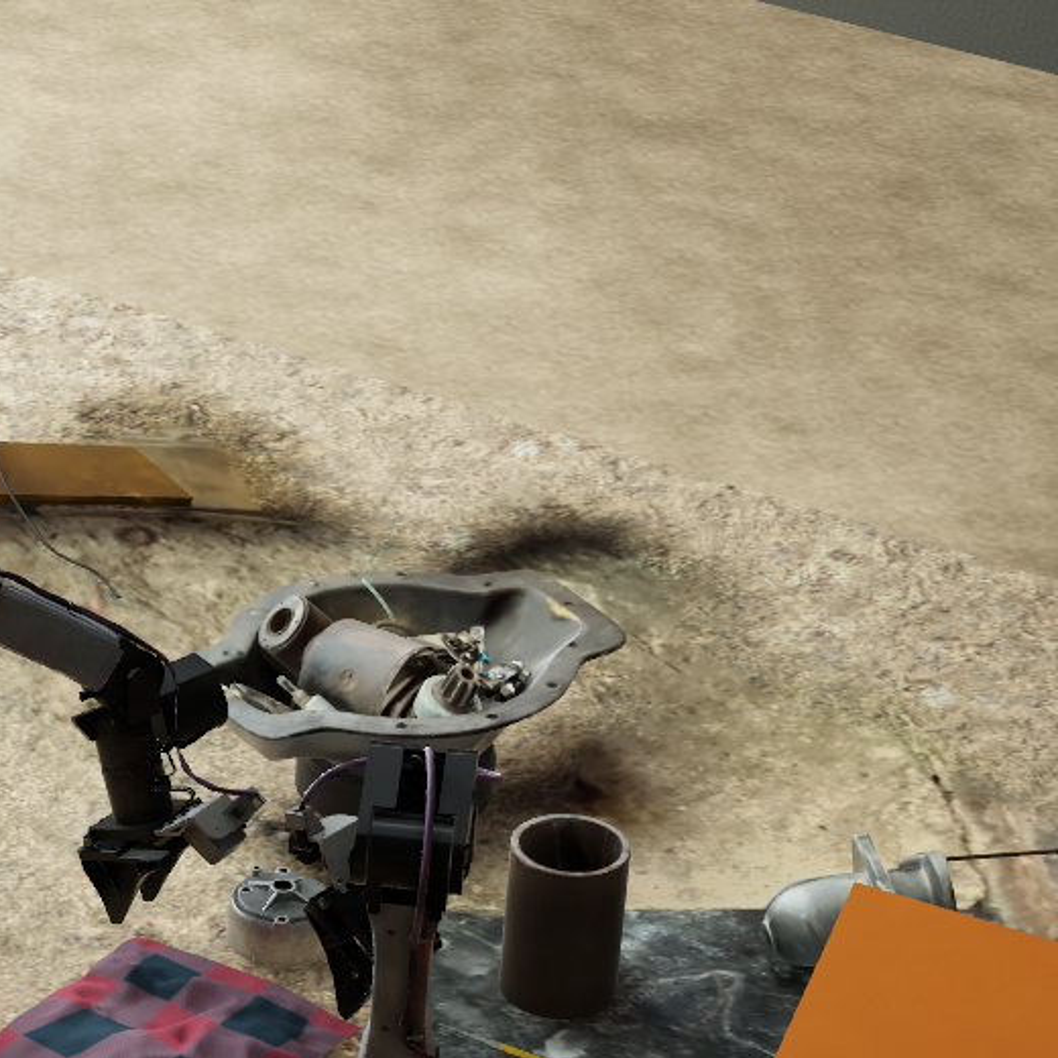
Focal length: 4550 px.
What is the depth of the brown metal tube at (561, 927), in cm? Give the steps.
Real size ~ 19.1 cm
Opposite edges: (553, 1019), (573, 814)
Size in pixels = sqrt((573 - 553)**2 + (1019 - 814)**2) = 206 px
Depth = focal length * real size / size in pixels = 4550 * 19.1 / 206 = 421.9 cm
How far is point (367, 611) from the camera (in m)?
4.61
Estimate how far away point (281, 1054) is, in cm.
411.7
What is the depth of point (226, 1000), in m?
4.19
